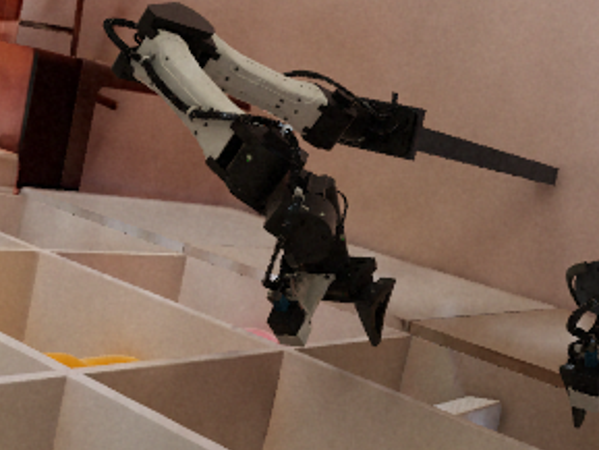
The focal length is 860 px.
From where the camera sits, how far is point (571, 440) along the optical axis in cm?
122.8

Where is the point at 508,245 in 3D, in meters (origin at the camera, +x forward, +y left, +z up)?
(2.092, -0.515, -0.051)

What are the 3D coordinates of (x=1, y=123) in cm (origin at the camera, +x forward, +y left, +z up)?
(206.6, 69.4, 23.6)

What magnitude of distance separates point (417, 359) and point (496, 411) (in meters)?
0.160

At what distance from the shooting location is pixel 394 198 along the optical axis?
90.28 inches

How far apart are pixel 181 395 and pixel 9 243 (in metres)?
0.629

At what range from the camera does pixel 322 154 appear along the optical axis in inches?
96.15

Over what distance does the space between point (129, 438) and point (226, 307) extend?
2.774 ft

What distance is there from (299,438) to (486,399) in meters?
0.354

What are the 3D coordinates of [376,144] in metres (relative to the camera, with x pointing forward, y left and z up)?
(1.347, -0.121, 0.126)

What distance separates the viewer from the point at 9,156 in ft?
6.550

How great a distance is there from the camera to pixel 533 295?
6.718 feet

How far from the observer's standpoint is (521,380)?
1.278 m

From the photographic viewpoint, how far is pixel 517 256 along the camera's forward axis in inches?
81.82

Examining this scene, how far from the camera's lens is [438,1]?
7.365 feet

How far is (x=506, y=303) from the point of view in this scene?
1.853 metres
